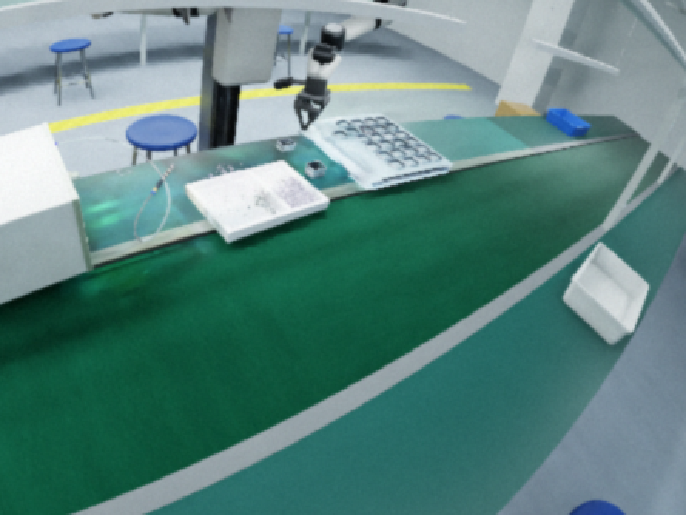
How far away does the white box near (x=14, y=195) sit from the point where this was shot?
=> approx. 20.8 inches
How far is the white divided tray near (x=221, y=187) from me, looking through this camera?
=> approx. 37.0 inches
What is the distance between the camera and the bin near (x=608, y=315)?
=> approx. 34.2 inches
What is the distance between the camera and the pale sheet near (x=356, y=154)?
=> approx. 44.9 inches
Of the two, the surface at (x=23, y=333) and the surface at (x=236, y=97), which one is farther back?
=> the surface at (x=236, y=97)
